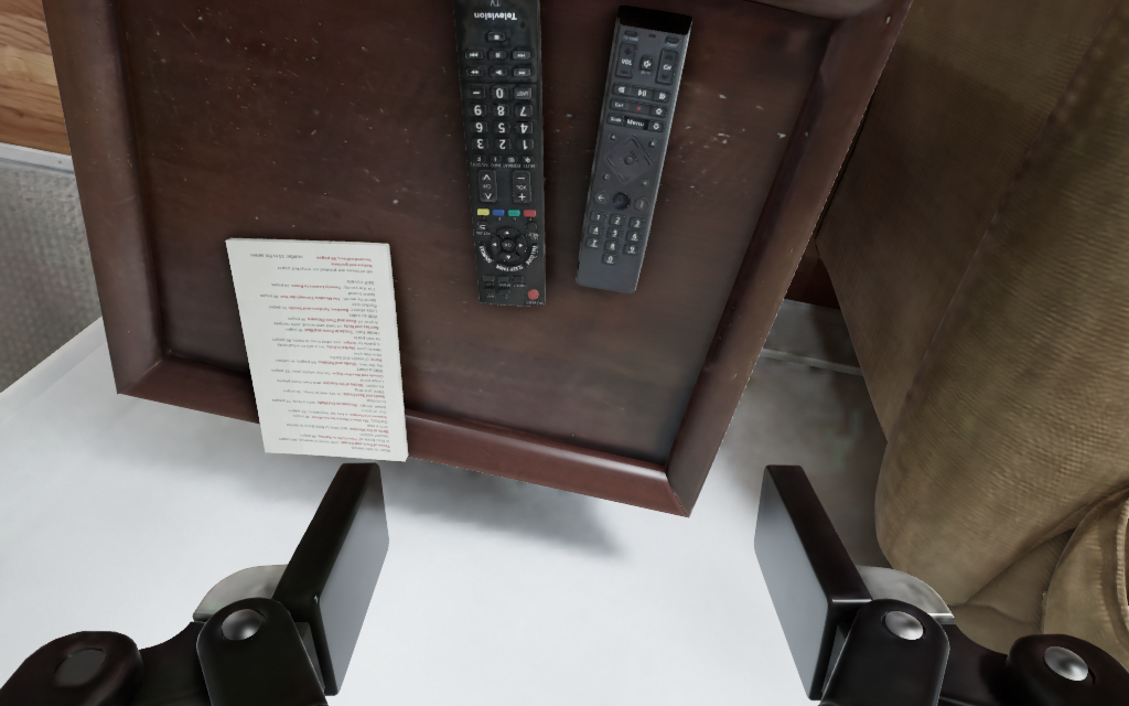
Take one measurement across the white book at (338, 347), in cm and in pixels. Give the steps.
Physical size: about 12.7 cm
Edges: (248, 355), (398, 342)
Size in the image = sqrt((398 - 248)^2 + (355 - 342)^2) = 151 px
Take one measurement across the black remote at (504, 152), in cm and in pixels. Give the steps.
Physical size: about 5.1 cm
Edges: (466, 153), (543, 151)
Size in the image = sqrt((543 - 466)^2 + (153 - 151)^2) = 77 px
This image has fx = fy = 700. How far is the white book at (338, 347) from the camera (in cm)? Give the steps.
Distance = focal length * physical size / size in the image = 700 * 12.7 / 151 = 58.9 cm
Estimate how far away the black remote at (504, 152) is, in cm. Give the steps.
Distance = focal length * physical size / size in the image = 700 * 5.1 / 77 = 46.4 cm
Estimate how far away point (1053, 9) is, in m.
0.611
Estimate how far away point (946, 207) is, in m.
0.735
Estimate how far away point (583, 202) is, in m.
0.494
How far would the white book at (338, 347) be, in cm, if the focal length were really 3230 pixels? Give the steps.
Distance = focal length * physical size / size in the image = 3230 * 12.7 / 151 = 271.7 cm
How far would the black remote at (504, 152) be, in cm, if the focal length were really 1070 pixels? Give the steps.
Distance = focal length * physical size / size in the image = 1070 * 5.1 / 77 = 70.9 cm
